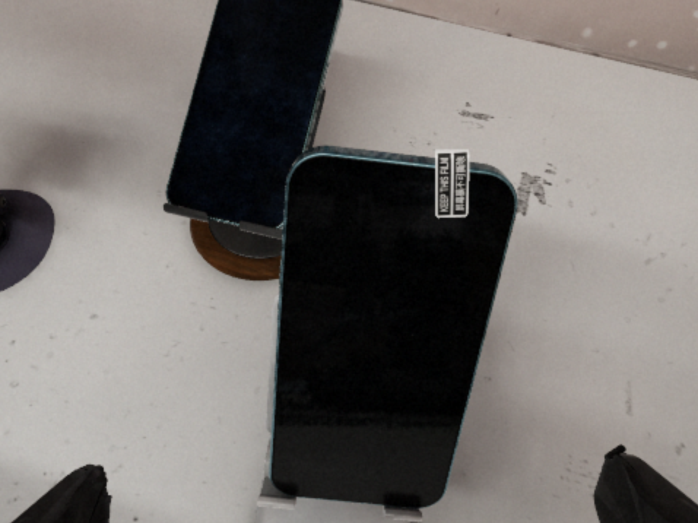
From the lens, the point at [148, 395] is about 0.283 m away.
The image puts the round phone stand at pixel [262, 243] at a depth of 0.329 m.
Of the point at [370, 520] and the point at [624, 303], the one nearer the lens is the point at [370, 520].
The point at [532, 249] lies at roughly 0.356 m from the camera.
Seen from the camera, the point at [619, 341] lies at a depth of 0.322 m.
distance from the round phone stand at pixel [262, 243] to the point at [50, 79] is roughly 0.246 m
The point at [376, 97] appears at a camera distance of 0.431 m.
